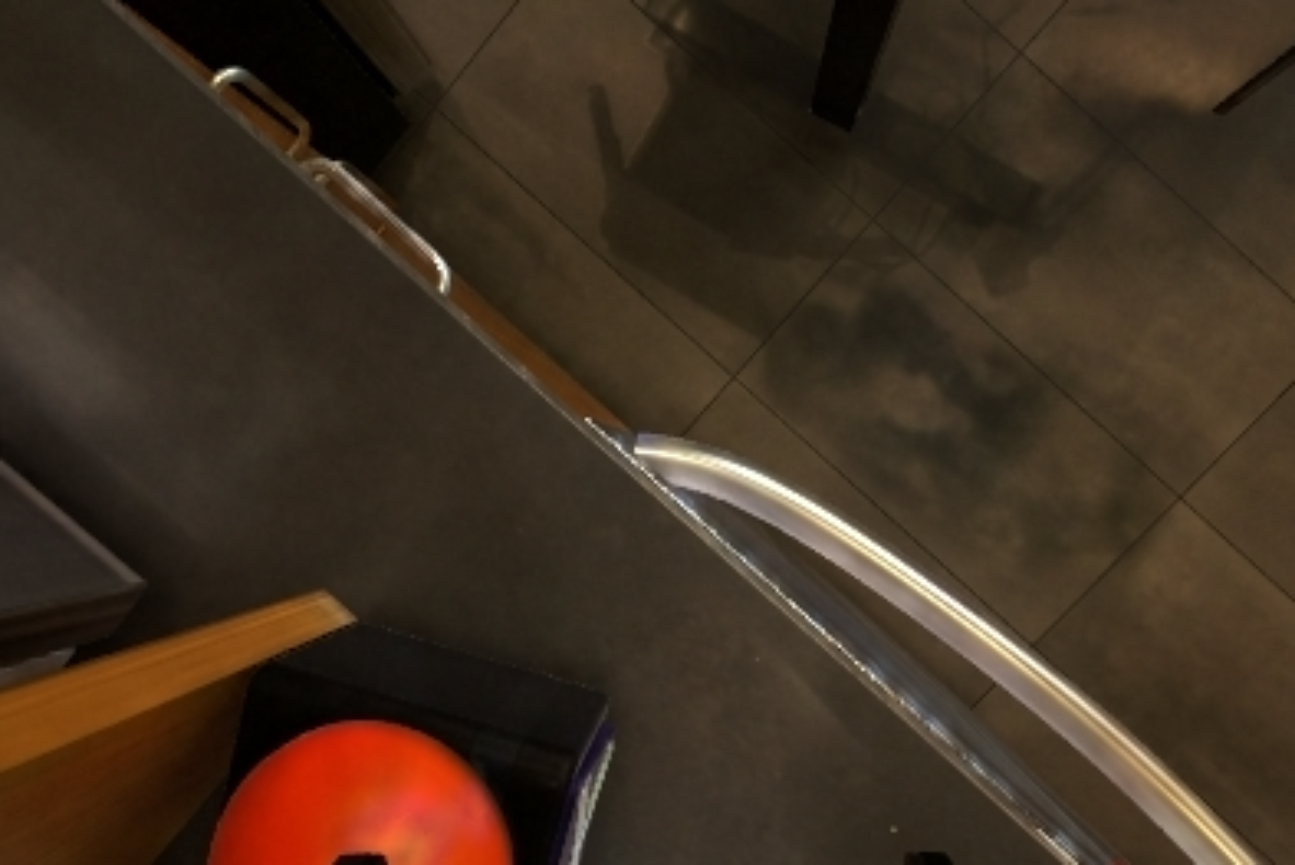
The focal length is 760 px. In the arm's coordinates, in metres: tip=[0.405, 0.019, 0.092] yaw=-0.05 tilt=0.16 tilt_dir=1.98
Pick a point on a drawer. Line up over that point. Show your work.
Drawer: pixel (392, 225)
Where the gripper would land: (689, 645)
Gap right in the image ≈ -0.160 m
Gap up in the image ≈ 0.194 m
Image right, in the arm's axes = (cos(yaw), sin(yaw)) = (cos(-0.05), sin(-0.05)) = (0.999, -0.050)
Image up, in the arm's axes = (-sin(yaw), cos(yaw)) = (0.050, 0.999)
Move = gap right × image right + gap up × image up = -0.160 × (0.999, -0.050) + 0.194 × (0.050, 0.999) = (-0.150, 0.202) m
New position = tip + move = (0.405, 0.019) + (-0.150, 0.202) = (0.255, 0.221) m
Distance to move = √((-0.150)² + 0.202²) = 0.252 m
Lined up already (within 0.02 m)? 0.252 ≥ 0.02, so no
